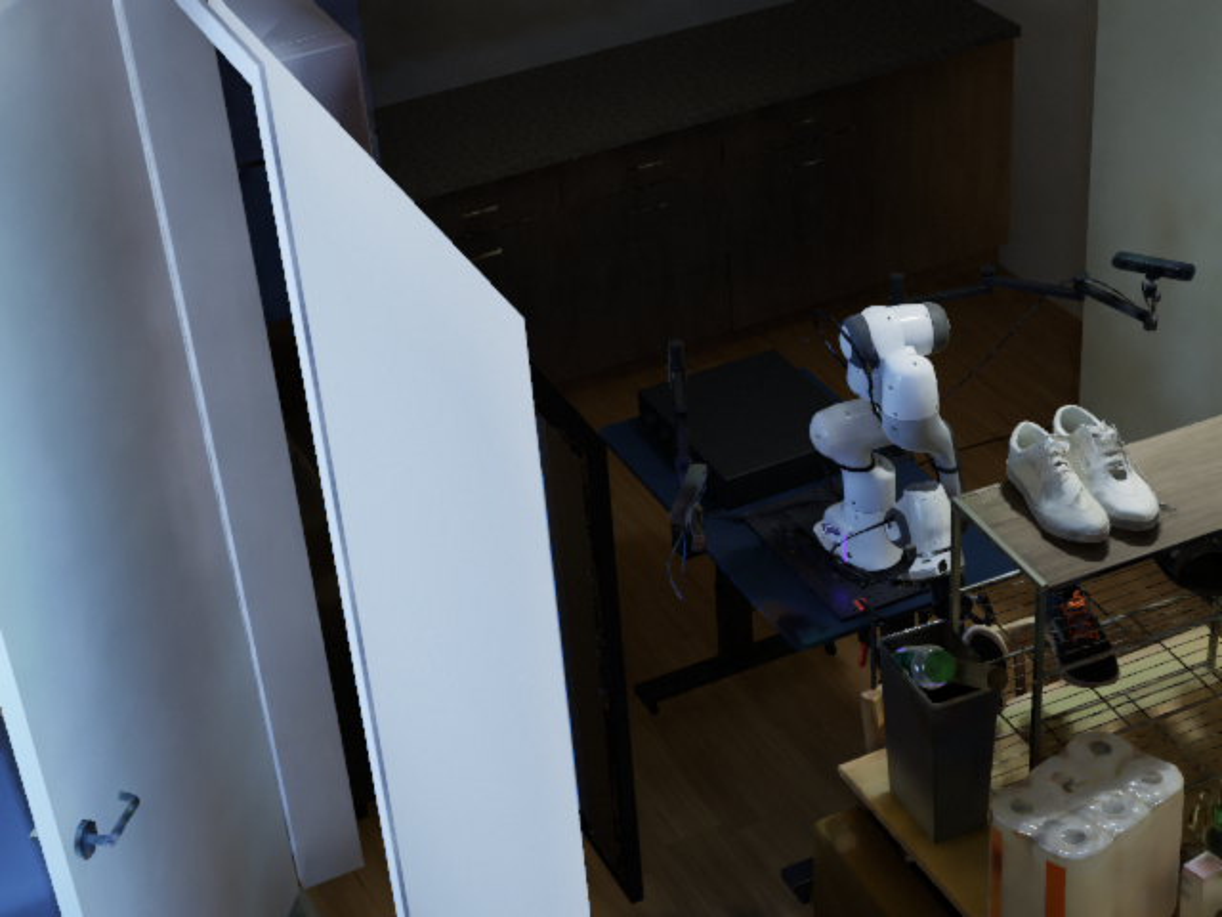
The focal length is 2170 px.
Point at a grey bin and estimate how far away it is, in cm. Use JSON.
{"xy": [955, 772], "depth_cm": 399.7}
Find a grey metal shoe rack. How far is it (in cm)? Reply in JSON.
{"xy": [1001, 514], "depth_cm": 388.2}
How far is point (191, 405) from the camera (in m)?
4.417
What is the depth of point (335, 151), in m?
2.932
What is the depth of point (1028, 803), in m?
3.732
